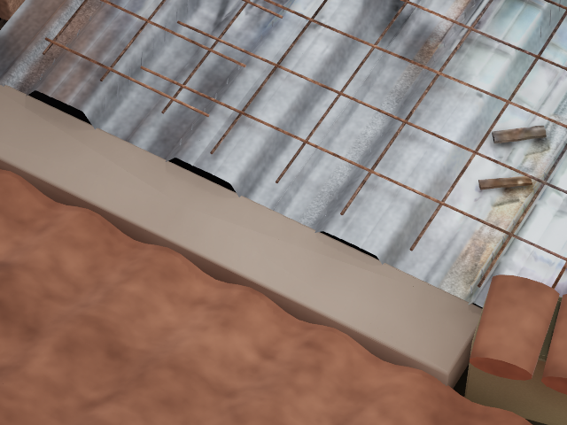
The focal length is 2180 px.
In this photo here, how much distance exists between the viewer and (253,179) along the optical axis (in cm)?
437.6

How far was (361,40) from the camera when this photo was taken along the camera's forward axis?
14.849 ft

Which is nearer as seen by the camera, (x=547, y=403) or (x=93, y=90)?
(x=547, y=403)

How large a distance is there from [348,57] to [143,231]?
0.615 meters

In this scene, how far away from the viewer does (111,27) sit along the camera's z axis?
455.6 cm

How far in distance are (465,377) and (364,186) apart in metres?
0.435

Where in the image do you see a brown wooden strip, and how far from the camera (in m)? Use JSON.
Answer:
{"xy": [510, 180], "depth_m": 4.397}

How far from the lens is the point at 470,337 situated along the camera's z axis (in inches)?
163.42

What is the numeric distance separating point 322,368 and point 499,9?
96.9cm

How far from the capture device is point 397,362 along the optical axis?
4163mm

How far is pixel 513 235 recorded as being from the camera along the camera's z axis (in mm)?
4243

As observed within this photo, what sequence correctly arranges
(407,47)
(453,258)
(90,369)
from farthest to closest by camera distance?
(407,47) → (453,258) → (90,369)

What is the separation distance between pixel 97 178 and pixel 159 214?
15.5 centimetres

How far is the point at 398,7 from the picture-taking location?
4.674 meters

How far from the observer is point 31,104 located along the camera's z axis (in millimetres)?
4488

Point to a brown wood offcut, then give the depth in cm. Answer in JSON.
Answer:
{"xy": [532, 135], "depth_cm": 446.6}

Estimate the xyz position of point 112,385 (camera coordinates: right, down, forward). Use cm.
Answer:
(-31.0, 31.4, 395.5)

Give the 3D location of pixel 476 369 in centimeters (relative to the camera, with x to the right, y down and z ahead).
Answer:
(36.0, 29.4, 406.6)

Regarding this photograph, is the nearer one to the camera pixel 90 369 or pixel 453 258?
pixel 90 369
